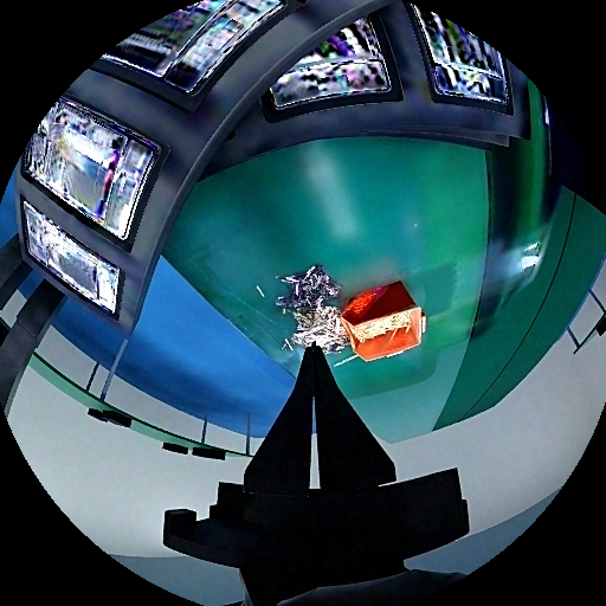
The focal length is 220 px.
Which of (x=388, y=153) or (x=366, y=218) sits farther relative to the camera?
(x=366, y=218)

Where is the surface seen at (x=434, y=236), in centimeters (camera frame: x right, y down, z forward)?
(19.6, -9.9, 27.4)

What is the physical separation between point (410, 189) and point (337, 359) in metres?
0.391

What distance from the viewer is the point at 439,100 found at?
82 millimetres

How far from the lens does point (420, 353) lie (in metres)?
0.509

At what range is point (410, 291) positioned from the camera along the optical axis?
353mm

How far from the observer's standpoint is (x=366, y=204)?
0.246m

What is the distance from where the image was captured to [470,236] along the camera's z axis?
26.9cm

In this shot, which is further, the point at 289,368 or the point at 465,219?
the point at 289,368

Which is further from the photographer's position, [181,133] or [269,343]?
[269,343]

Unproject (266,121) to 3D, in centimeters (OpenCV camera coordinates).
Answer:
(-2.1, -10.7, 9.7)

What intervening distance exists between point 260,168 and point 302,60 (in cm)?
15.0

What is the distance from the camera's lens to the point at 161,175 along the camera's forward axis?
0.091 m

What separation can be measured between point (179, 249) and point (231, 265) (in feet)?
0.278

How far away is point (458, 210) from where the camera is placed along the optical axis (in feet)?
0.790

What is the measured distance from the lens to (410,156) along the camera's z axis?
19.8cm

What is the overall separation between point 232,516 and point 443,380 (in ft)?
2.811

